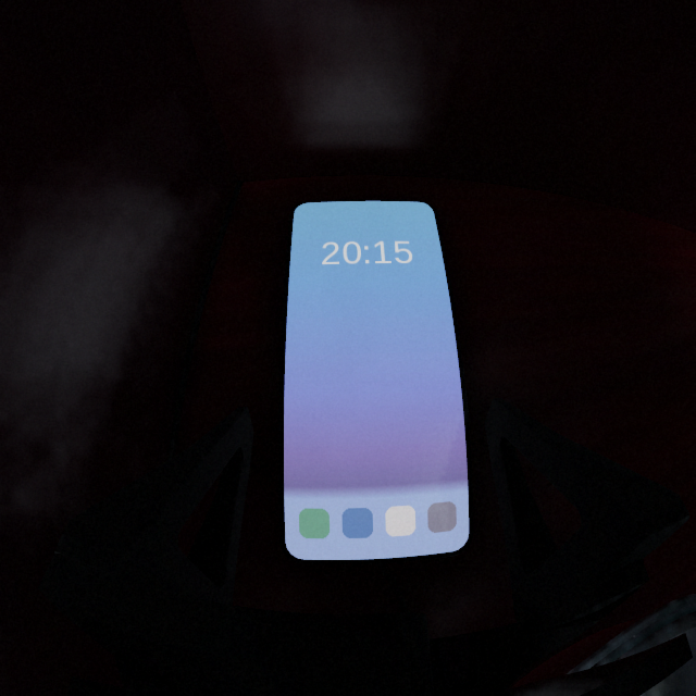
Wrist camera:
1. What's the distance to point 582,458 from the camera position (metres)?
0.067
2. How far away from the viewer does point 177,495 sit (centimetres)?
6.4
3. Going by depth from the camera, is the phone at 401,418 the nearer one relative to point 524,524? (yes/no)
no
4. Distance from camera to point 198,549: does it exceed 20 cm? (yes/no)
no
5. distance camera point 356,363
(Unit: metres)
0.135
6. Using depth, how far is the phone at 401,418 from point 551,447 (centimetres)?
6.2
